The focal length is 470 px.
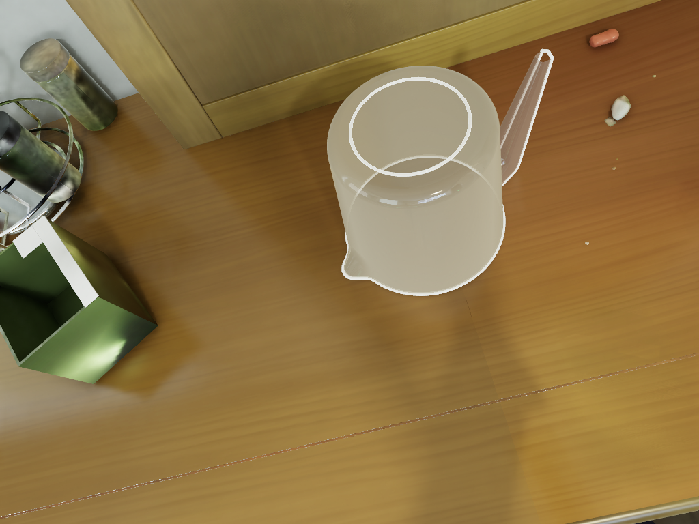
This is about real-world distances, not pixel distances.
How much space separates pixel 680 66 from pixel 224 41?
1.259 ft

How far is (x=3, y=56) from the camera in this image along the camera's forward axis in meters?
0.477

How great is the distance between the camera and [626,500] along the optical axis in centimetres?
28.5

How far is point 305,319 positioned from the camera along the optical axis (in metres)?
0.376

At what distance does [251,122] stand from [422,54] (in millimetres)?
175

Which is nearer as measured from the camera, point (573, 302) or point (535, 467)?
point (535, 467)

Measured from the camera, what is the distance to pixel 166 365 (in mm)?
386

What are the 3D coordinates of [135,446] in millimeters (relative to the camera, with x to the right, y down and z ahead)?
(-166, 143, 364)

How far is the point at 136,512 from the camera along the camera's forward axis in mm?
344

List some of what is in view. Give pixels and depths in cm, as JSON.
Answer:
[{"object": "translucent container", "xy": [438, 210], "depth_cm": 27.1}, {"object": "open green box", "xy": [81, 318], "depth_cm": 33.7}, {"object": "jar", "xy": [56, 65], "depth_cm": 44.2}]

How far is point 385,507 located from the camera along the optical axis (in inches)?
12.25

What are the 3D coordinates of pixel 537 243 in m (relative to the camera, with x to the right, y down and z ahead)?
(0.145, -0.014, 0.361)

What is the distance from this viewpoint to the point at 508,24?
1.374ft

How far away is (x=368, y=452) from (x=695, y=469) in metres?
0.202

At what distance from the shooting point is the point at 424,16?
401mm

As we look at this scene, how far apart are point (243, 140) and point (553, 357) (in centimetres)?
34.1

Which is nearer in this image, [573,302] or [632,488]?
[632,488]

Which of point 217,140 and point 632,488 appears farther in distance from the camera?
point 217,140
